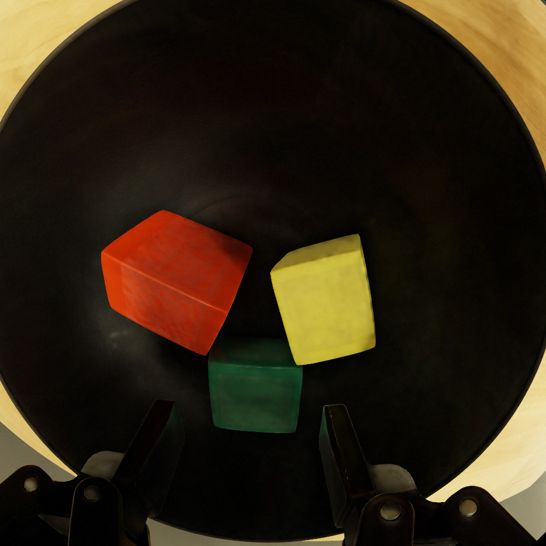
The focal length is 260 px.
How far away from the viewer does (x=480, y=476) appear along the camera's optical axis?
16.1cm

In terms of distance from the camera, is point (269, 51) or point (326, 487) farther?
point (326, 487)

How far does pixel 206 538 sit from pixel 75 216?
0.34m

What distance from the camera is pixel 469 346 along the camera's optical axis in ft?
0.23

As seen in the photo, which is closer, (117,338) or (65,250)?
(65,250)

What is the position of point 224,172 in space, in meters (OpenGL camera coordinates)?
(-0.018, 0.038, -0.093)

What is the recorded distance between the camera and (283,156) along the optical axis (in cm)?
8.9

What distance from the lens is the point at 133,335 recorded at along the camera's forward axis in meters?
0.11

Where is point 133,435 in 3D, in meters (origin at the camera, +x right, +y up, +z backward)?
(-0.061, -0.072, -0.089)

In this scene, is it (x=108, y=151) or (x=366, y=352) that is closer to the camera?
(x=108, y=151)

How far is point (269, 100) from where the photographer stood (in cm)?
6.9

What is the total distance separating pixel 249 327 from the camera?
109 mm

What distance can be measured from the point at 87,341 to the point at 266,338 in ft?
0.26

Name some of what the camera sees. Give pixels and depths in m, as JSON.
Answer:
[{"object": "green block", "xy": [245, 366], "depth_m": 0.088}, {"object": "red block", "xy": [157, 271], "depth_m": 0.066}, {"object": "yellow block", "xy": [332, 314], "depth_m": 0.077}]

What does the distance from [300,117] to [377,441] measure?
4.99 inches

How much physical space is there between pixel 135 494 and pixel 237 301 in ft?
0.26

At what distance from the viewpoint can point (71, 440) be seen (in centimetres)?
6.6

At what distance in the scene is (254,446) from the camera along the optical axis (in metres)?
0.11
